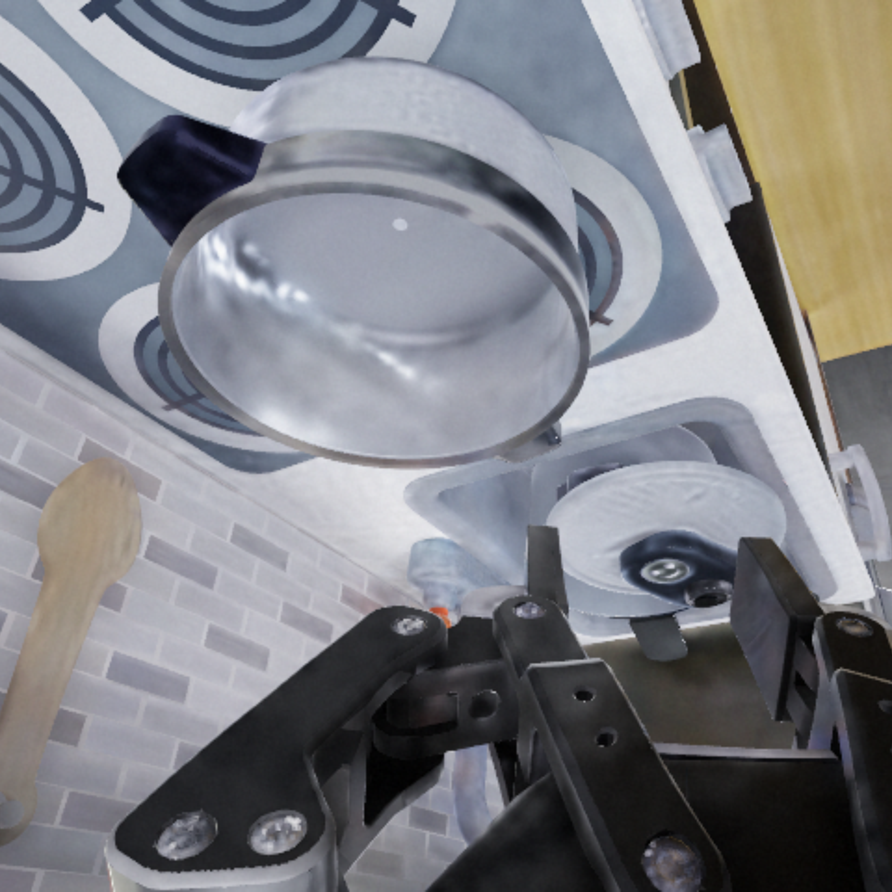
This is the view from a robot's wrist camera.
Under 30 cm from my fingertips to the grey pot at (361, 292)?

Yes.

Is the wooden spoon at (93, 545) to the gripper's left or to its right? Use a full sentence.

In this image, the wooden spoon at (93, 545) sits on the gripper's left.

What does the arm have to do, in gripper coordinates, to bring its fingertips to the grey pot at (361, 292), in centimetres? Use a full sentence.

The TCP reaches the grey pot at (361, 292) after a tool-frame translation of 8.8 cm to the left, 5.0 cm up and 12.8 cm forward.

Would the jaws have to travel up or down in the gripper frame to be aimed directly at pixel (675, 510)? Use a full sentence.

For pointing at pixel (675, 510), the required vertical shift in the gripper's own frame is down.

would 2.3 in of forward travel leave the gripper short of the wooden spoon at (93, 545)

Yes.

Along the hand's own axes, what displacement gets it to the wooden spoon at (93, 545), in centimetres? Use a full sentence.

In the end effector's own frame, reaching the wooden spoon at (93, 545) takes a move of 20.9 cm to the left, 5.6 cm down and 13.6 cm forward.

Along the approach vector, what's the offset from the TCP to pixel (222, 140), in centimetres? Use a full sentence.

The along-axis distance from the fingertips to pixel (222, 140) works out to 3.3 cm.

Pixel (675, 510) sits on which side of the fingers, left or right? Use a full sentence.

Pixel (675, 510) is positioned to the gripper's right.

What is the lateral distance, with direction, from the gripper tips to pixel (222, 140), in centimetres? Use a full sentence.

Seen from the wrist camera, pixel (222, 140) is offset from the fingertips by 9.8 cm to the left.

